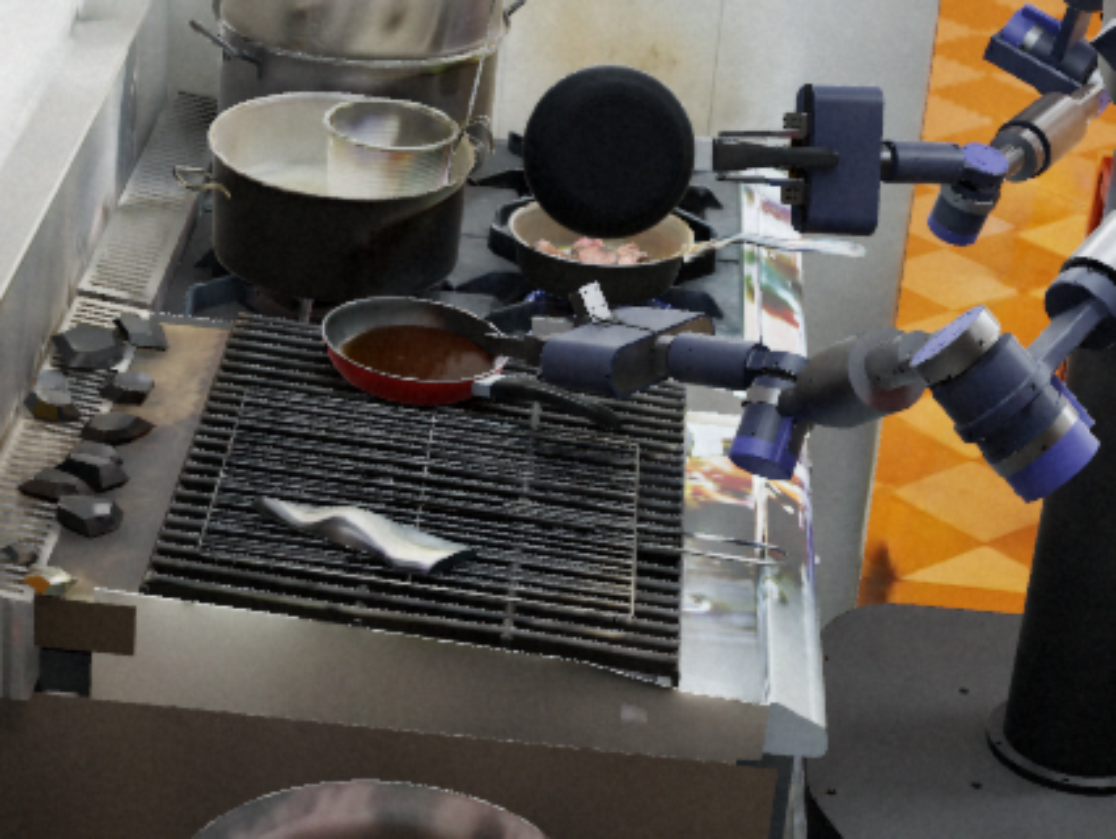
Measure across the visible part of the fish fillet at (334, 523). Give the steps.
Real size ≈ 18.4 cm
Edge pixels: (262, 497), (453, 566)
Apparent size = √((453 - 262)² + (566 - 497)²) = 203 px
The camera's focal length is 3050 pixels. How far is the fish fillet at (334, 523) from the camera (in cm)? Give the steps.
Depth = focal length · real size / apparent size = 3050 · 18.4 / 203 = 276.5 cm
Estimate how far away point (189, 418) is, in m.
2.905
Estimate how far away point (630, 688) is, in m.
2.576
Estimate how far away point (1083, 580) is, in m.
3.176
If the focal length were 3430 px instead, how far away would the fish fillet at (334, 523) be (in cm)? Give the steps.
Depth = focal length · real size / apparent size = 3430 · 18.4 / 203 = 310.9 cm
